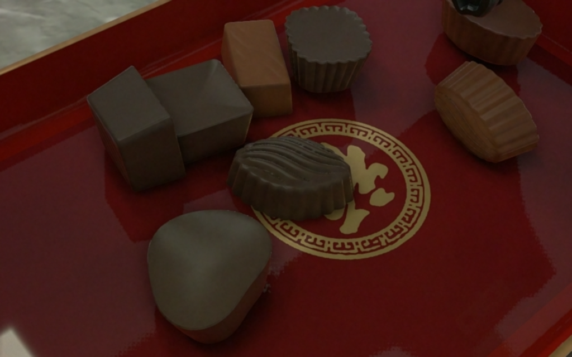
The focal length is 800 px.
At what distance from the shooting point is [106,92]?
0.744 feet

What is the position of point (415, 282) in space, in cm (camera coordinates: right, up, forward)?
(3.6, -2.9, 21.9)

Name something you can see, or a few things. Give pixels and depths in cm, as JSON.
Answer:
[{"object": "brown oblong chocolate", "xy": [507, 124], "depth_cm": 23.6}, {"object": "dark chocolate", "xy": [278, 177], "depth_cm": 22.5}]

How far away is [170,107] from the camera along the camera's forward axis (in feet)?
0.782

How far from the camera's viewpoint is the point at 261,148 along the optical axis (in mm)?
231

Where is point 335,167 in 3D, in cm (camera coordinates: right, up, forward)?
(1.4, 0.3, 22.8)

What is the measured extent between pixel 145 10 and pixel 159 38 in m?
0.011

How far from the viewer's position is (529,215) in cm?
23.7

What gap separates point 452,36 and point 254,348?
0.140 metres

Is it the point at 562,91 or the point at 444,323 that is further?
the point at 562,91

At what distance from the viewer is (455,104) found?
24.4 centimetres

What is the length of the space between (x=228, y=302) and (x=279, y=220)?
45 mm

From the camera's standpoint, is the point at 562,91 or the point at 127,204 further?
the point at 562,91

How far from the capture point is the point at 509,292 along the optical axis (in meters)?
0.219

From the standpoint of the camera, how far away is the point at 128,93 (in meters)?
0.225

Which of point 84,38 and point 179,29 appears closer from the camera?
point 84,38

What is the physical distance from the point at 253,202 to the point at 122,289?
0.045 m

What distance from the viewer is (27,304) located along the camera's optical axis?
20.8 cm
